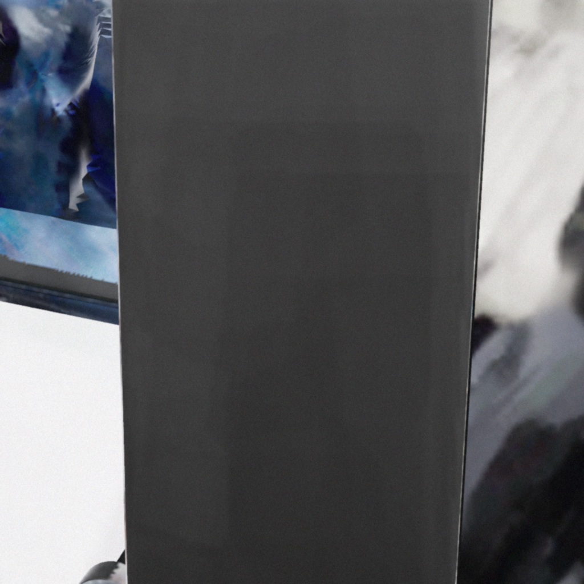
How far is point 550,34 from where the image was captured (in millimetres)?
203

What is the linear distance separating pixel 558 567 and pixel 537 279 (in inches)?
5.18

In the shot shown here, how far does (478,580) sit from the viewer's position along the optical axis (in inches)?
9.20

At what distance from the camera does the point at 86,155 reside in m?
0.415

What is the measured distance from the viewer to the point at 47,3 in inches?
16.18

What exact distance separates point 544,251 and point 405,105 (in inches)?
7.66

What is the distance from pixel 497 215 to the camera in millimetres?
212

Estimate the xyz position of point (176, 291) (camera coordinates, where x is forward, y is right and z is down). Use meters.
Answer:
(0.046, -0.010, 0.000)

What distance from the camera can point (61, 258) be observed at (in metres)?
0.451

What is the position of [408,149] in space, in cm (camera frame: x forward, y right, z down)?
(4.5, 1.0, -1.2)

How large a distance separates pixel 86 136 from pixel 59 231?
0.103m

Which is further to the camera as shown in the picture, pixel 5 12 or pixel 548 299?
pixel 5 12

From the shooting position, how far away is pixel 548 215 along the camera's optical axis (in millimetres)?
212

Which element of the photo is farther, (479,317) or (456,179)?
(479,317)

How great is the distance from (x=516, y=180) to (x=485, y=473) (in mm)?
126

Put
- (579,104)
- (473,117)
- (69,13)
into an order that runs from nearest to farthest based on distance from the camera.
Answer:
1. (473,117)
2. (579,104)
3. (69,13)

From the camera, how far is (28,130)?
42.9 centimetres

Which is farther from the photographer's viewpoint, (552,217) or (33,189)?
(33,189)

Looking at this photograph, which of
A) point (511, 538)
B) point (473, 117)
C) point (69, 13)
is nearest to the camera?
point (473, 117)

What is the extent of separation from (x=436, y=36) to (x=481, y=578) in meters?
0.253

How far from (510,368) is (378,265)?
0.198 metres

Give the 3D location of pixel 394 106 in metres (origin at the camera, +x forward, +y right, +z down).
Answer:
(0.044, 0.009, -0.016)

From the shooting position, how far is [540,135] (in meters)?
0.208
